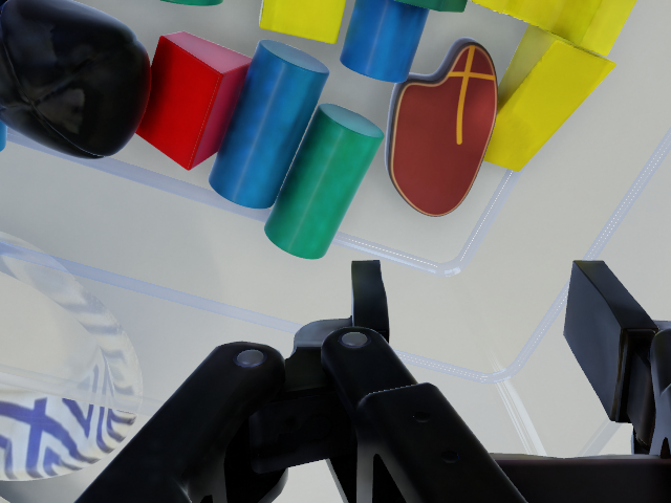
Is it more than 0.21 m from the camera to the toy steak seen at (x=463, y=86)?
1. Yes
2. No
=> 1.
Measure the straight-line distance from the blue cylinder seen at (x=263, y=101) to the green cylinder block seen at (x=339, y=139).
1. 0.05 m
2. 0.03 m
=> 2.
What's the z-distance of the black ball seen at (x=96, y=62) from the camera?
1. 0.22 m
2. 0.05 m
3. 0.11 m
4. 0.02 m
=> 1.
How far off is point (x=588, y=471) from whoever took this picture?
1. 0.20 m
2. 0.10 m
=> 2.
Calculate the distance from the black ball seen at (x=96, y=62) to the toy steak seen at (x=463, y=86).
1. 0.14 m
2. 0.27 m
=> 1.
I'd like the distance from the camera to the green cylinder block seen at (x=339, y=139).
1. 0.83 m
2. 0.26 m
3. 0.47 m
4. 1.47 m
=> 2.
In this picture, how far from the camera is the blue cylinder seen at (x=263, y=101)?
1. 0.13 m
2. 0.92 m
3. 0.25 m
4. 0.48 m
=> 3.
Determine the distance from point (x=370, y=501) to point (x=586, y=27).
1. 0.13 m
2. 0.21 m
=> 2.
